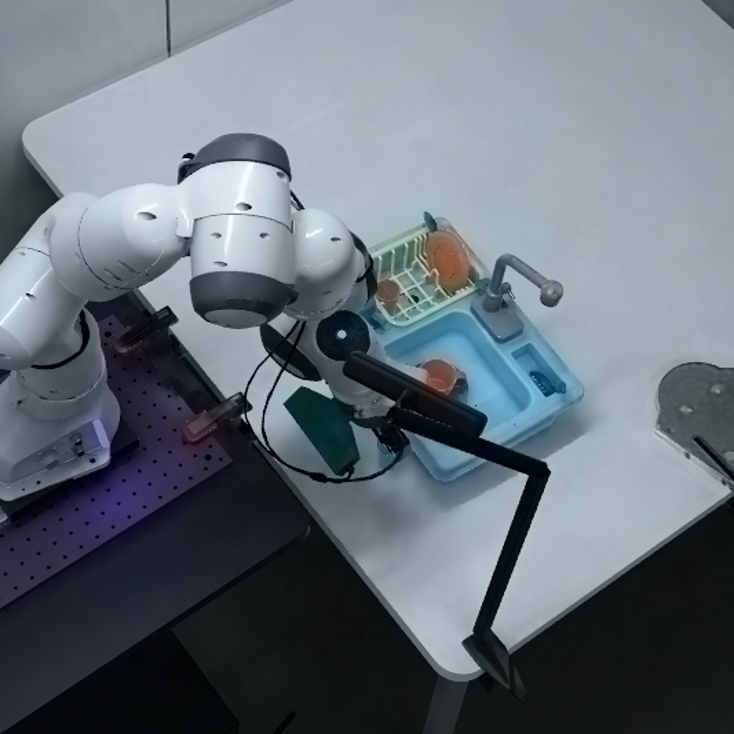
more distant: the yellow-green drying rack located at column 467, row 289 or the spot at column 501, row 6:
The spot at column 501, row 6
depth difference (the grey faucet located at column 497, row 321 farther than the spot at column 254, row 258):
0.74 m
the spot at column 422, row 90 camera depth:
2.94 m
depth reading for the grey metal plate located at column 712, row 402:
2.60 m
